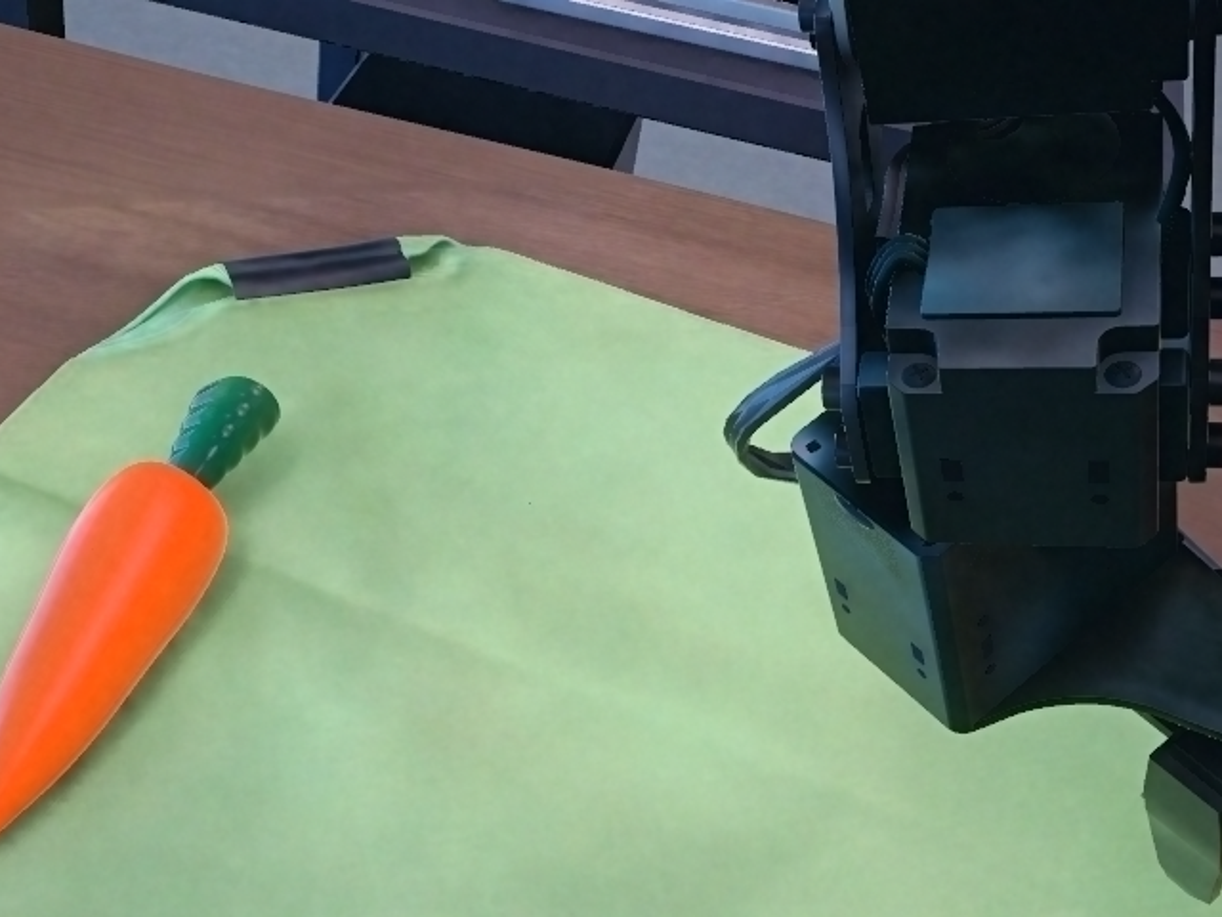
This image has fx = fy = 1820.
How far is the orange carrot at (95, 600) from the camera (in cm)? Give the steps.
Real size ≈ 2.8 cm
Endpoints: (49, 573), (167, 643)
Size in the image = sqrt((167 - 49)^2 + (643 - 573)^2) = 137 px
Depth = focal length * real size / size in the image = 1820 * 2.8 / 137 = 37.2 cm
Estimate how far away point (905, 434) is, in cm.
21.2
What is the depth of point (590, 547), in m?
0.421
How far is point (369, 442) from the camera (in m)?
0.440
